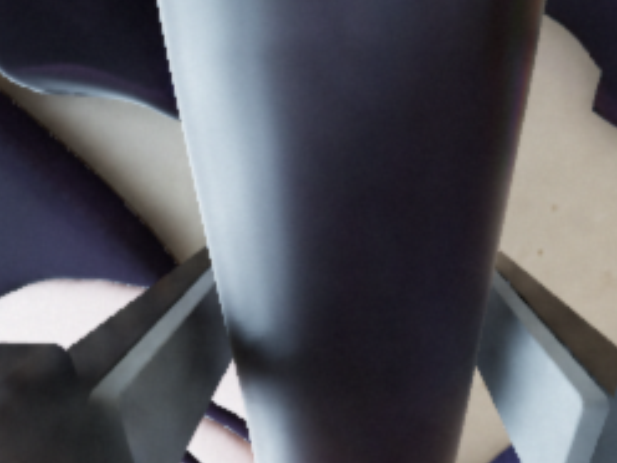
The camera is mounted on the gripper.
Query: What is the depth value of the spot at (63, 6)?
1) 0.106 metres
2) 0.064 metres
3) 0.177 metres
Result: 3
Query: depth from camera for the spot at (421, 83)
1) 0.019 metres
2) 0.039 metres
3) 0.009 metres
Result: 2
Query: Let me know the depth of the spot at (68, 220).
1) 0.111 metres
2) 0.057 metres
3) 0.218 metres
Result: 3
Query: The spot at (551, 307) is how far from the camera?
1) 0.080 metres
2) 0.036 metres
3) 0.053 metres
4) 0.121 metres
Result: 3
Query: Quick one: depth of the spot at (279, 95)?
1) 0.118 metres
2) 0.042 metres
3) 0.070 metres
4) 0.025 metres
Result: 2
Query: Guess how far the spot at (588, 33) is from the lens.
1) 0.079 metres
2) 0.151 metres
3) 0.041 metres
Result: 2
